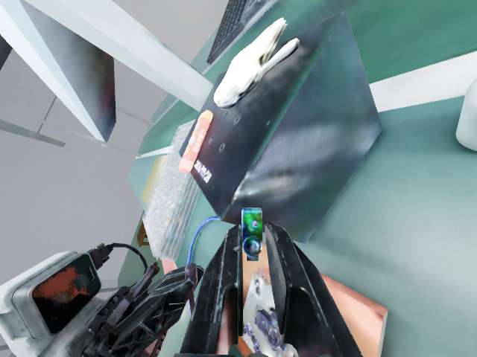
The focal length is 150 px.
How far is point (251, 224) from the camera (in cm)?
9.7
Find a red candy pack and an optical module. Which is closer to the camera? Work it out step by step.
Red candy pack: pixel (188, 164), depth ≈ 17.3 cm
Optical module: pixel (250, 245), depth ≈ 9.5 cm
Depths: 9.5 < 17.3
Closer to the camera: optical module
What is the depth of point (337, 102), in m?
0.109
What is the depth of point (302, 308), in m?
0.048
